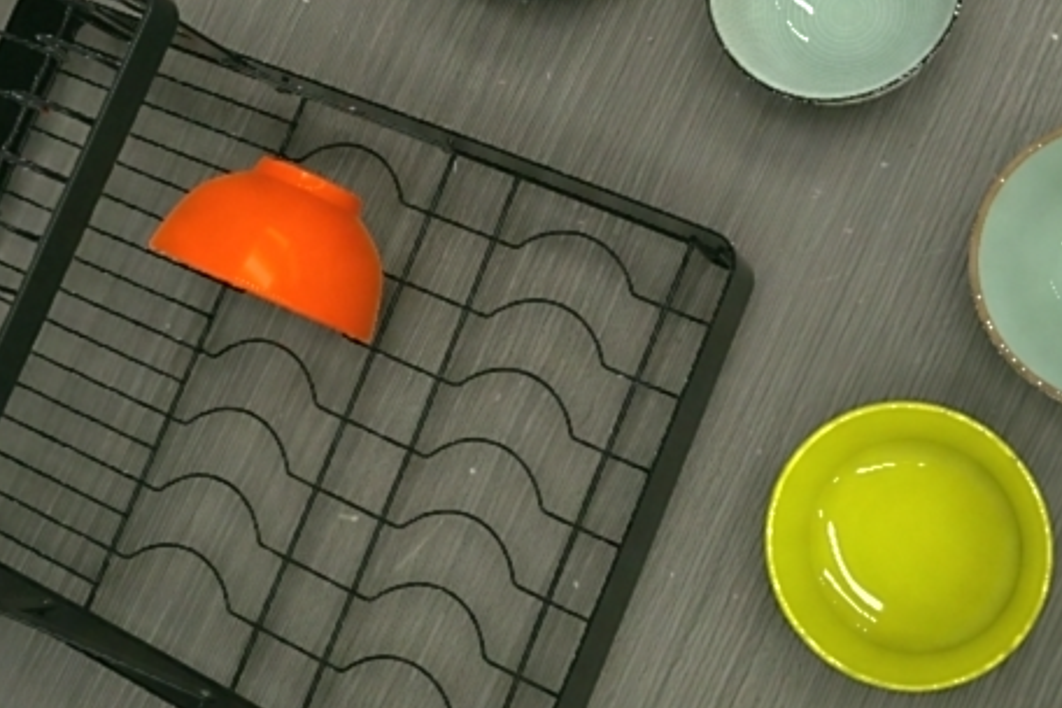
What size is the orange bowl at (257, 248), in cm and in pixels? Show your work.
True size: about 9.3 cm
Edge pixels: (191, 193), (381, 277)
Size in the image = sqrt((381 - 191)^2 + (277 - 193)^2) = 208 px
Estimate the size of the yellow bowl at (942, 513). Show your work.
True size: about 11.2 cm
Edge pixels: (909, 402), (909, 689)
Size in the image = 689 - 402 = 287 px
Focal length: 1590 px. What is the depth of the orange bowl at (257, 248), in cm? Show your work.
Distance from the camera = focal length * true size / size in the image = 1590 * 9.3 / 208 = 71.1 cm
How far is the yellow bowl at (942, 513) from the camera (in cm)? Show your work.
Distance from the camera = focal length * true size / size in the image = 1590 * 11.2 / 287 = 62.0 cm
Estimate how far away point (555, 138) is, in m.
0.781
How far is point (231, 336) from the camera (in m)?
0.811
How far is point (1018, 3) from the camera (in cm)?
72.6
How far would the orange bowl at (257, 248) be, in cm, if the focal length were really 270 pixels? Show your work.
Distance from the camera = focal length * true size / size in the image = 270 * 9.3 / 208 = 12.1 cm
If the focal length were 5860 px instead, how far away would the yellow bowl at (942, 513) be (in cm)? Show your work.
Distance from the camera = focal length * true size / size in the image = 5860 * 11.2 / 287 = 228.7 cm
